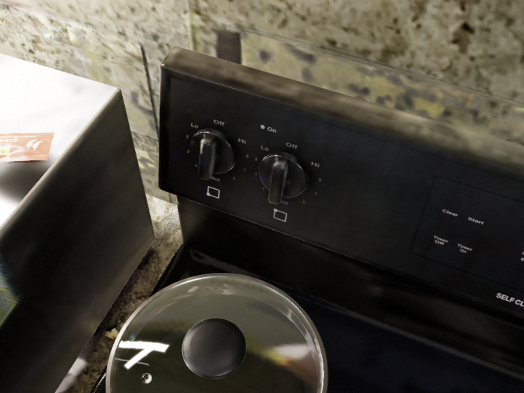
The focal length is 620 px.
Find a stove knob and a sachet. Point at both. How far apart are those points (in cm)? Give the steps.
Stove knob: at (276, 168), depth ≈ 55.1 cm
Sachet: at (18, 147), depth ≈ 57.0 cm
Gap across the image ≈ 23.9 cm
Depth gap = 57.0 - 55.1 = 1.9 cm
Straight-line distance = √(gap across the image² + depth gap²) = √(23.9² + 1.9²) = 24.0 cm
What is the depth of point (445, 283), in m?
0.57
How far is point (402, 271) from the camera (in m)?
0.59
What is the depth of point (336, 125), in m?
0.53
